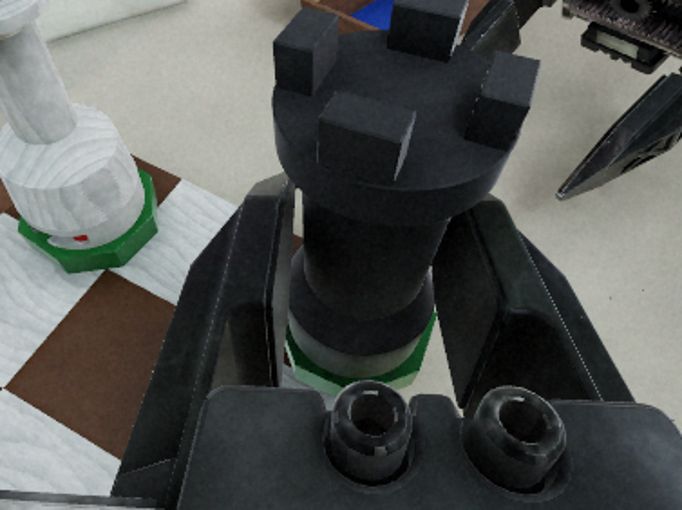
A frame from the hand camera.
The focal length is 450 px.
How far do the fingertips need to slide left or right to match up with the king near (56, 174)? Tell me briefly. Maybe 0.087 meters left.
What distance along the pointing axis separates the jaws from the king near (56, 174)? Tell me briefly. Looks like 0.013 meters.
